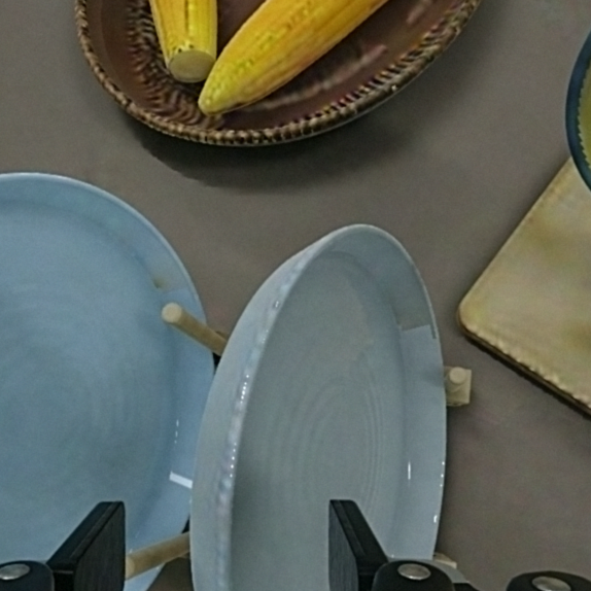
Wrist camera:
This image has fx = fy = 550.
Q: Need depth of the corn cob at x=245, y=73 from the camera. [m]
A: The depth is 0.344 m.
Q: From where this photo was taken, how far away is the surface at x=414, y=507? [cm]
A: I'd estimate 27.8 cm.
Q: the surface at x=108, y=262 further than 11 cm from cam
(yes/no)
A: yes
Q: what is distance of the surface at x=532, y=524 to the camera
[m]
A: Approximately 0.290 m.
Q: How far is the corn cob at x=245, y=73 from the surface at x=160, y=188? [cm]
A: The distance is about 9.7 cm.
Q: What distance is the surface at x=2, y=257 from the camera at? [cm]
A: It's 19.6 cm away.
